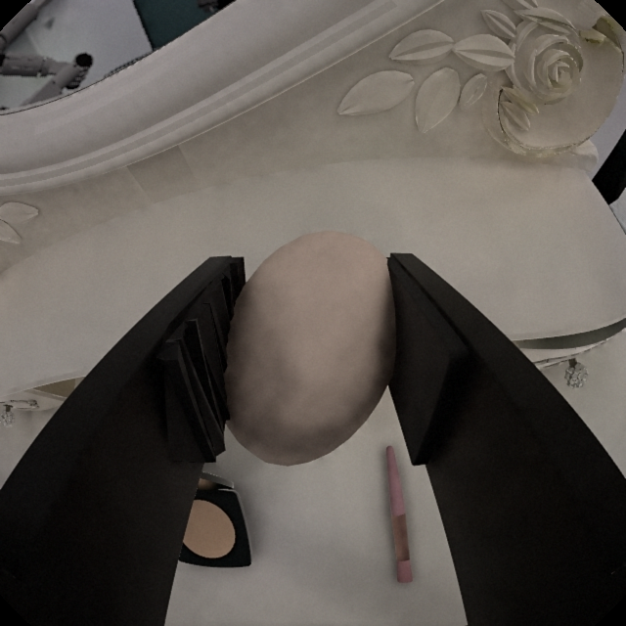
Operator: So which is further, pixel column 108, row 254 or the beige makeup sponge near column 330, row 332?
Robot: pixel column 108, row 254
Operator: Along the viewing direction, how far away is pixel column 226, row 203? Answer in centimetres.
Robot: approximately 17.3 centimetres
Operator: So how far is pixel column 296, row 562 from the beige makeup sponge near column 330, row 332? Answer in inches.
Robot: approximately 8.6 inches
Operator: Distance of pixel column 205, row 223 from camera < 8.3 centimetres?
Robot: no
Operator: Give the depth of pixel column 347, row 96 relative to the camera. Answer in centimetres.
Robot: approximately 12.9 centimetres
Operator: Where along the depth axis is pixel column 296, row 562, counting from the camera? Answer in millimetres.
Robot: approximately 164 millimetres
